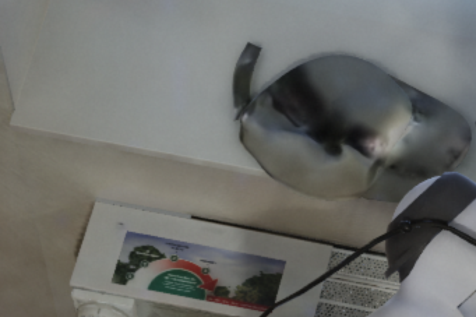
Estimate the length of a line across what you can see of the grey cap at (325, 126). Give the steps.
Real size: about 28.7 cm
Edge pixels: (233, 114), (470, 145)
Size in the image = sqrt((470 - 233)^2 + (145 - 114)^2) = 239 px
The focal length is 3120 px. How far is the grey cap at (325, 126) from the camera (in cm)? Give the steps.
Depth = focal length * real size / size in the image = 3120 * 28.7 / 239 = 374.7 cm
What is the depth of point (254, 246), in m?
3.849
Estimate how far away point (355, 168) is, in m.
3.664
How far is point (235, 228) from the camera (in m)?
3.861
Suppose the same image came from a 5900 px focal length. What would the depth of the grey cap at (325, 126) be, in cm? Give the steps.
Depth = focal length * real size / size in the image = 5900 * 28.7 / 239 = 708.5 cm
